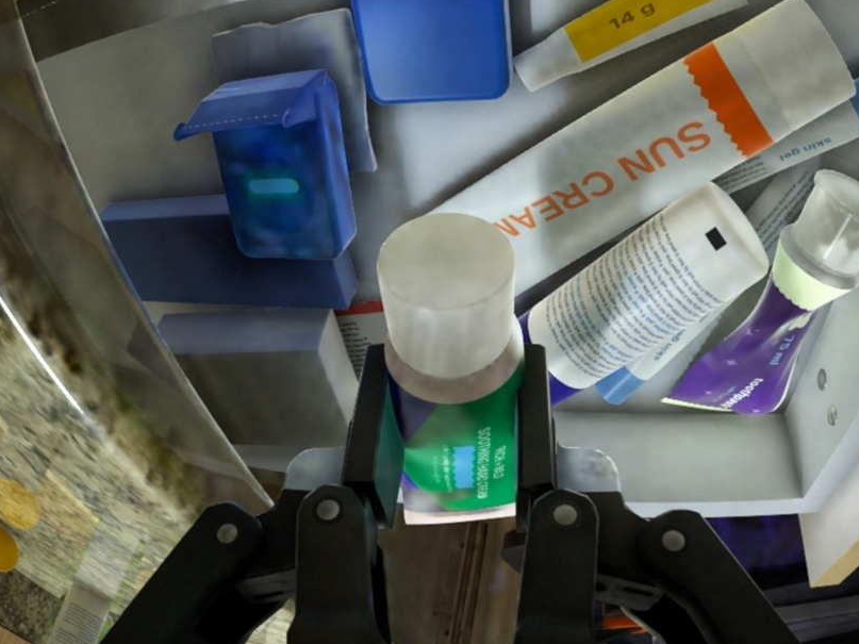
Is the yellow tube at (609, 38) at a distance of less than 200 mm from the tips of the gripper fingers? yep
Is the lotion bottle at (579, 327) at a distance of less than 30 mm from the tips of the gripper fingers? nope
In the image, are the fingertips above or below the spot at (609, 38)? below
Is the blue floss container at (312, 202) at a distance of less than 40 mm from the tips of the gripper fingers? nope
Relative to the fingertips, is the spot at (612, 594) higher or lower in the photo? lower
